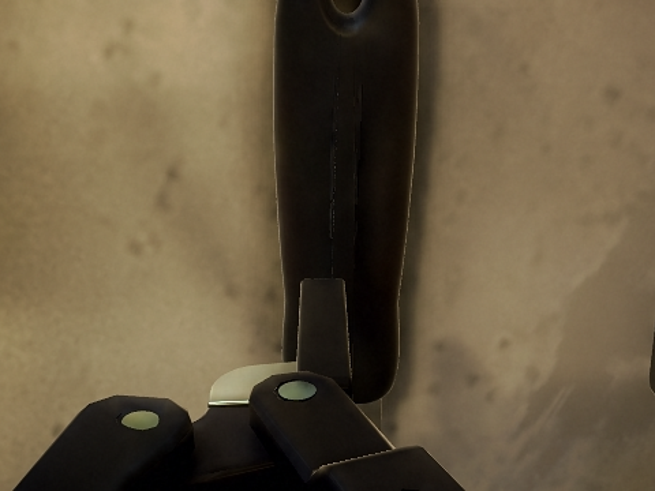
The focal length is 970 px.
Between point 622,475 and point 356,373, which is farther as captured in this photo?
point 622,475

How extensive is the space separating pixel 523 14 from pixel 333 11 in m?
0.05

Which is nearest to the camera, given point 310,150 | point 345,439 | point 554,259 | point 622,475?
point 345,439

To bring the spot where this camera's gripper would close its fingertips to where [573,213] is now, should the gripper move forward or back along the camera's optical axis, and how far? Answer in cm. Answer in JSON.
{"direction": "forward", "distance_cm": 6.3}

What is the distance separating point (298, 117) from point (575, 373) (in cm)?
9.9

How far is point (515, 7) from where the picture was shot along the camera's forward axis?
216 millimetres

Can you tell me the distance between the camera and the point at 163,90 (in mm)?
223

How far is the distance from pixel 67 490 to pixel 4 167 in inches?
5.73

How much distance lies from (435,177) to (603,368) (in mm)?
67

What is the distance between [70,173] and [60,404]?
0.204ft

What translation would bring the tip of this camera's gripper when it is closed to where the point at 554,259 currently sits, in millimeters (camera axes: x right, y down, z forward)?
(26, -10, 68)

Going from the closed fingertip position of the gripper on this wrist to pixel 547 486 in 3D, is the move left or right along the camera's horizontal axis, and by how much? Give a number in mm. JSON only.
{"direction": "right", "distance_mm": 29}

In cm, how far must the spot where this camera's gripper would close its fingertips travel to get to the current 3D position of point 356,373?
6.5

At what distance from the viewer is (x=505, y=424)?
25.2 centimetres

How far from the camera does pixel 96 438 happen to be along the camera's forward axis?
109 millimetres

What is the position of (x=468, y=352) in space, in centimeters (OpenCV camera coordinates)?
(3.6, 2.7, 24.5)

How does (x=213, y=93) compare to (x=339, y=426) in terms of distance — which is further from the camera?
(x=213, y=93)

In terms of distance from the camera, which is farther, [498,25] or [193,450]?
[498,25]

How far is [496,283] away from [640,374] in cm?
4.6

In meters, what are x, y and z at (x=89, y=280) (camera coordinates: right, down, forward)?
(-0.058, 0.009, 0.239)

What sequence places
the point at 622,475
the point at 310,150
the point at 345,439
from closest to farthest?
the point at 345,439 < the point at 310,150 < the point at 622,475

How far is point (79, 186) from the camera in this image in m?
0.23

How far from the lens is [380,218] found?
21.6cm

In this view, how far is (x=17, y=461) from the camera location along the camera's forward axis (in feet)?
0.84

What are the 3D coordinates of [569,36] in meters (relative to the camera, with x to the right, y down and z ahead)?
(0.054, -0.047, 0.218)

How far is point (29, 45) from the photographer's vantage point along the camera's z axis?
8.65 inches

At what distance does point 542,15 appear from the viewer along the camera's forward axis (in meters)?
0.22
